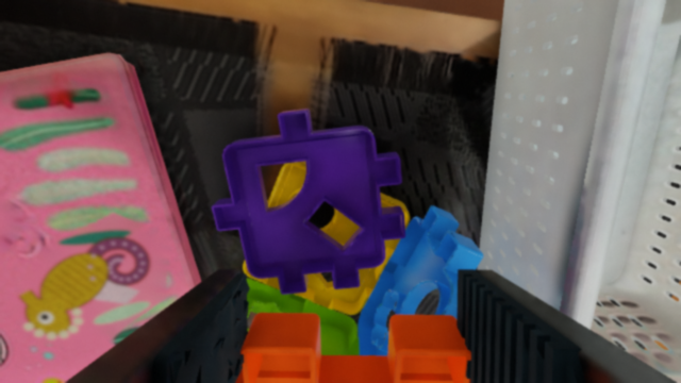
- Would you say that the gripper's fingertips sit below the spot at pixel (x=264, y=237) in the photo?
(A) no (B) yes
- B
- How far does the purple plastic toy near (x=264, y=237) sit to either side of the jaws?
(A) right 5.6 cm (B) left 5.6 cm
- B
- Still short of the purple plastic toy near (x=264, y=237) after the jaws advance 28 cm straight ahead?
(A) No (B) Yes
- A
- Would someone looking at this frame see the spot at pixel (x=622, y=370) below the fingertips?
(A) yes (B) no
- A
